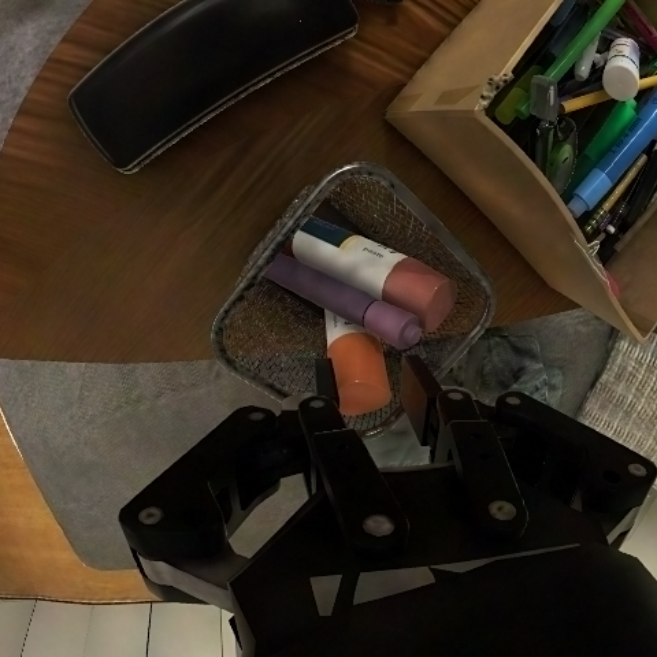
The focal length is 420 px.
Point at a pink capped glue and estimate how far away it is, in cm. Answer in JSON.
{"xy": [355, 258], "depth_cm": 19.6}
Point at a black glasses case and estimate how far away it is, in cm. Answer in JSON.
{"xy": [126, 84], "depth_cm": 16.9}
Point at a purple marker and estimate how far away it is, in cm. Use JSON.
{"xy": [327, 285], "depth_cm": 20.1}
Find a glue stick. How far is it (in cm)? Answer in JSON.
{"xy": [622, 47], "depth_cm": 15.7}
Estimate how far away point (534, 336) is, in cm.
85.5
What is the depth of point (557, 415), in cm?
10.7
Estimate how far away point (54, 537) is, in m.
1.491
